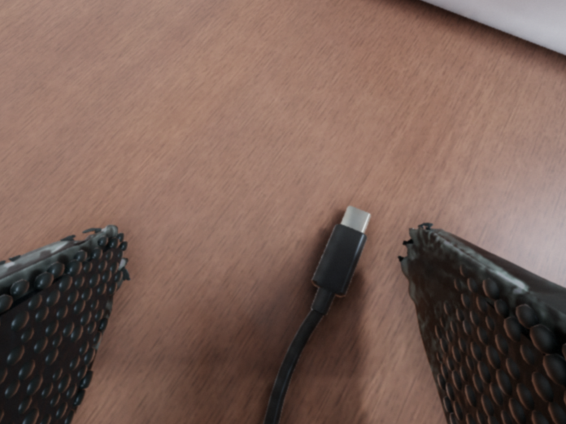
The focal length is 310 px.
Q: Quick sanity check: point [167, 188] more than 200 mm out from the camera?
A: Nope
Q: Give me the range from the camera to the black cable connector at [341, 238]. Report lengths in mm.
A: 99
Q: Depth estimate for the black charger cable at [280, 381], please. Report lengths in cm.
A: 9
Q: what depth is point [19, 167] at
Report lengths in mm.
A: 122
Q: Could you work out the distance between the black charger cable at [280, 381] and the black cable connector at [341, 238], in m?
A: 0.04
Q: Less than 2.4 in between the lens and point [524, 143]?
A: Nope
